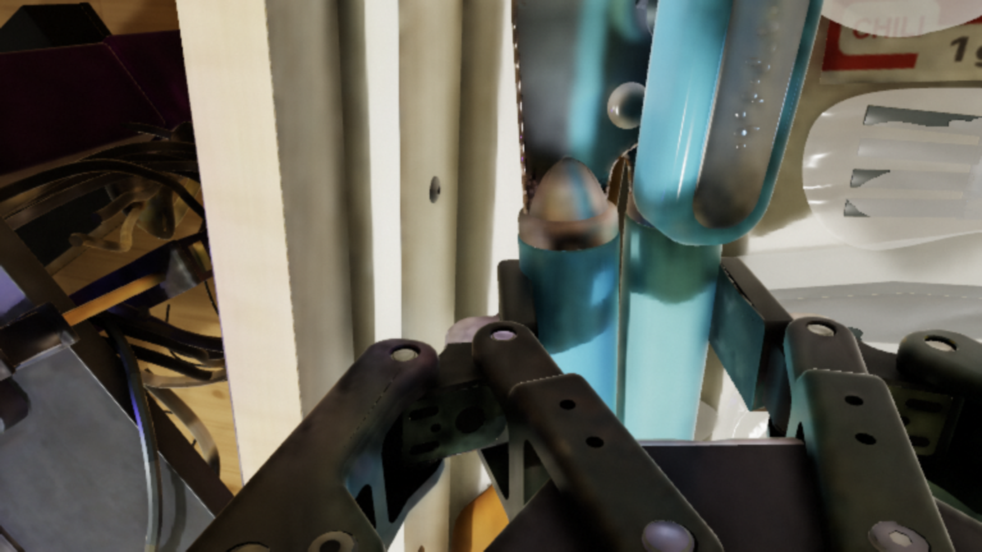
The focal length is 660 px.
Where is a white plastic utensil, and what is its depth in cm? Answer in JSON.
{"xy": [854, 155], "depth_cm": 18.0}
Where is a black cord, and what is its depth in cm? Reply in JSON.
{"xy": [122, 341], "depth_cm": 28.5}
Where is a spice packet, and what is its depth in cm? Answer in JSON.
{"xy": [955, 49], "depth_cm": 16.6}
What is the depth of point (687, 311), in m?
0.158
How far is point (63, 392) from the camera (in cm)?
28.2
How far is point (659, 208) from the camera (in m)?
0.126
